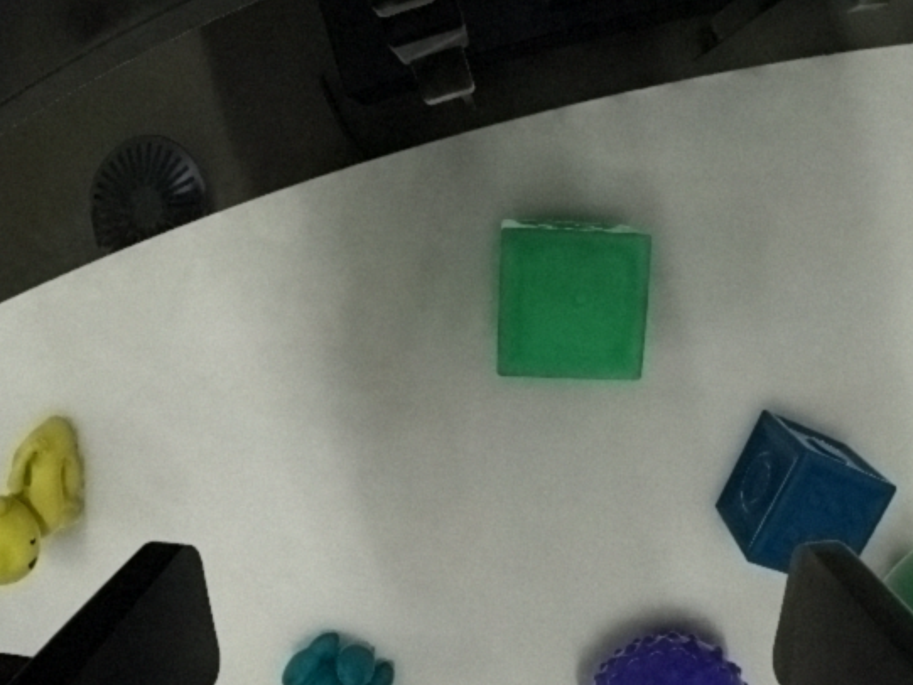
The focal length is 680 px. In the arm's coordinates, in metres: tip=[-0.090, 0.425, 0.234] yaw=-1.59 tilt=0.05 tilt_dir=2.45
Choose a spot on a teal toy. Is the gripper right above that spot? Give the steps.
Teal toy: at (313, 684)
Going straight down, the gripper lands at: (506, 343)
Error right in the picture ~ -0.098 m
Error up in the picture ~ -0.184 m
Picture right, in the arm's axes = (cos(yaw), sin(yaw)) = (cos(-1.59), sin(-1.59)) = (-0.019, -1.000)
Picture up, in the arm's axes = (-sin(yaw), cos(yaw)) = (1.000, -0.019)
Move = error right * picture right + error up * picture up = -0.098 * (-0.019, -1.000) + (-0.184) * (1.000, -0.019) = (-0.182, 0.101) m
Target = tip + move = (-0.090, 0.425) + (-0.182, 0.101) = (-0.272, 0.526) m
Length of the move = sqrt((-0.182)**2 + 0.101**2) = 0.208 m
Lined up (within 0.02 m)? 0.208 >= 0.02, so no
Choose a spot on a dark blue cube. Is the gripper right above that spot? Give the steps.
Dark blue cube: at (822, 478)
Going straight down, the gripper lands at: (506, 343)
Error right in the picture ~ 0.131 m
Error up in the picture ~ -0.055 m
Picture right, in the arm's axes = (cos(yaw), sin(yaw)) = (cos(-1.59), sin(-1.59)) = (-0.019, -1.000)
Picture up, in the arm's axes = (-sin(yaw), cos(yaw)) = (1.000, -0.019)
Move = error right * picture right + error up * picture up = 0.131 * (-0.019, -1.000) + (-0.055) * (1.000, -0.019) = (-0.057, -0.130) m
Target = tip + move = (-0.090, 0.425) + (-0.057, -0.130) = (-0.147, 0.295) m
Length of the move = sqrt((-0.057)**2 + (-0.130)**2) = 0.142 m
Lined up (within 0.02 m)? 0.142 >= 0.02, so no
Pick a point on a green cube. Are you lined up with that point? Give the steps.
Green cube: at (594, 292)
Going straight down, the gripper lands at: (506, 343)
Error right in the picture ~ 0.032 m
Error up in the picture ~ 0.019 m
Picture right, in the arm's axes = (cos(yaw), sin(yaw)) = (cos(-1.59), sin(-1.59)) = (-0.019, -1.000)
Picture up, in the arm's axes = (-sin(yaw), cos(yaw)) = (1.000, -0.019)
Move = error right * picture right + error up * picture up = 0.032 * (-0.019, -1.000) + 0.019 * (1.000, -0.019) = (0.018, -0.032) m
Target = tip + move = (-0.090, 0.425) + (0.018, -0.032) = (-0.072, 0.393) m
Length of the move = sqrt(0.018**2 + (-0.032)**2) = 0.037 m
Lined up (within 0.02 m)? 0.037 >= 0.02, so no
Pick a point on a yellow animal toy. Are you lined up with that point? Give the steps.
Yellow animal toy: at (4, 540)
Going straight down, the gripper lands at: (506, 343)
Error right in the picture ~ -0.240 m
Error up in the picture ~ -0.095 m
Picture right, in the arm's axes = (cos(yaw), sin(yaw)) = (cos(-1.59), sin(-1.59)) = (-0.019, -1.000)
Picture up, in the arm's axes = (-sin(yaw), cos(yaw)) = (1.000, -0.019)
Move = error right * picture right + error up * picture up = -0.240 * (-0.019, -1.000) + (-0.095) * (1.000, -0.019) = (-0.090, 0.242) m
Target = tip + move = (-0.090, 0.425) + (-0.090, 0.242) = (-0.180, 0.667) m
Length of the move = sqrt((-0.090)**2 + 0.242**2) = 0.258 m
Lined up (within 0.02 m)? 0.258 >= 0.02, so no
